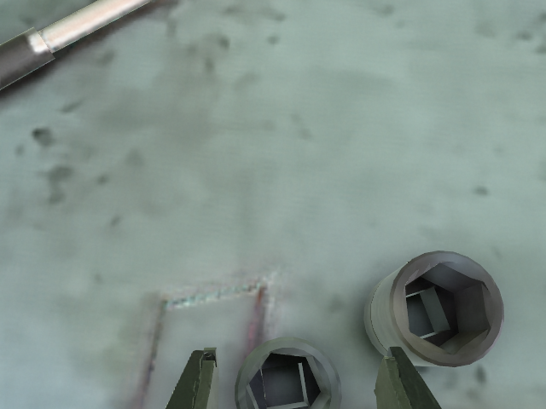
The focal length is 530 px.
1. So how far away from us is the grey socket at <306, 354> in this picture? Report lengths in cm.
12.7
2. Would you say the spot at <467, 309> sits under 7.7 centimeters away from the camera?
No.
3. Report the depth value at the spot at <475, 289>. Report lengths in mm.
137
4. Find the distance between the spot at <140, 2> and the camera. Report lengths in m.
0.191
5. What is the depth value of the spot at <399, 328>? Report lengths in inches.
5.1
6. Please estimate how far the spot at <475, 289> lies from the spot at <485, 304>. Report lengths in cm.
0.6
